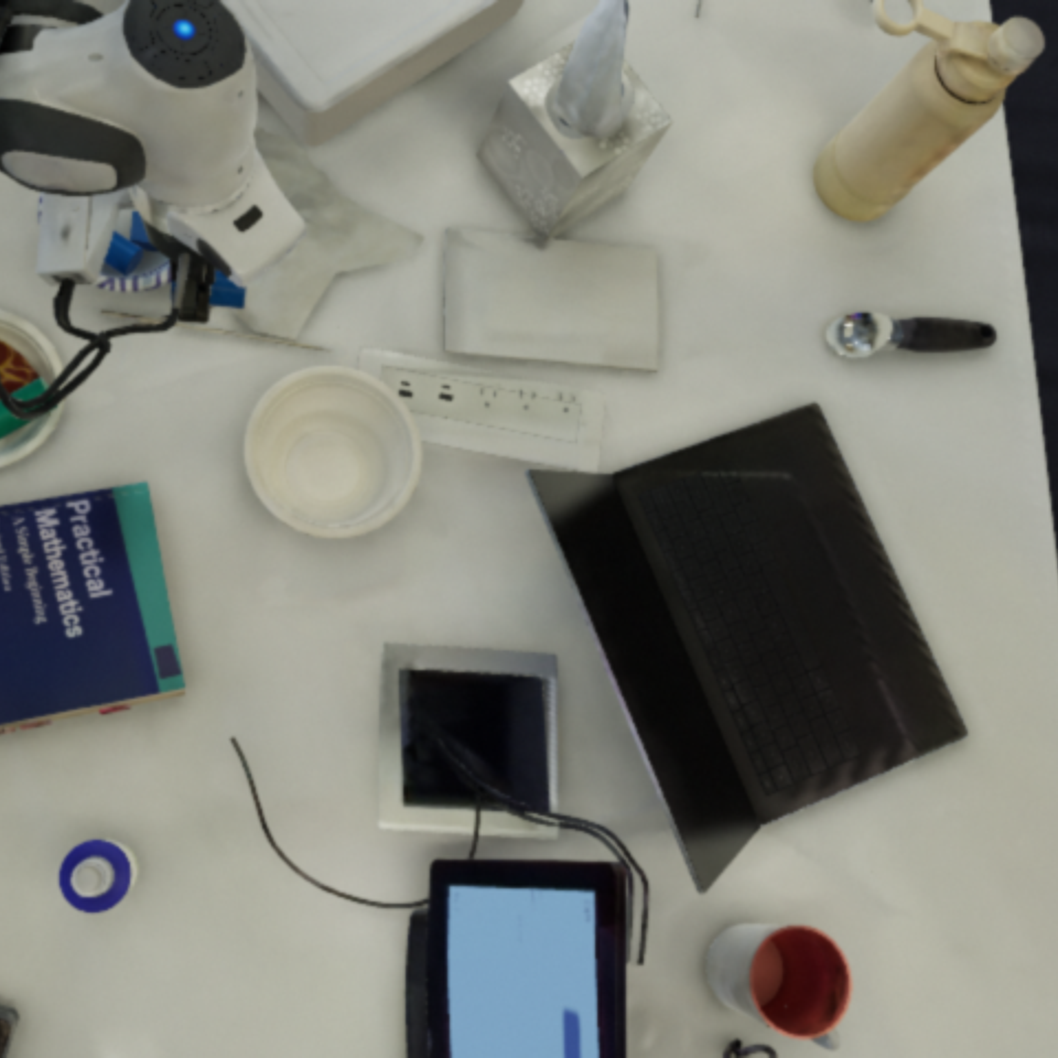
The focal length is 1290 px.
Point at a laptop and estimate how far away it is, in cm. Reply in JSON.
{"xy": [757, 682], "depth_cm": 117.4}
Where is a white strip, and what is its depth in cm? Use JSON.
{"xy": [523, 406], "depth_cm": 121.4}
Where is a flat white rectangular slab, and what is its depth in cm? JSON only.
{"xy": [497, 281], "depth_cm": 123.3}
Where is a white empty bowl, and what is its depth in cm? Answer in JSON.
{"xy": [303, 459], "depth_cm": 116.3}
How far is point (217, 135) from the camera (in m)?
0.779
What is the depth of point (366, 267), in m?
1.222
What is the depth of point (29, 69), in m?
0.751
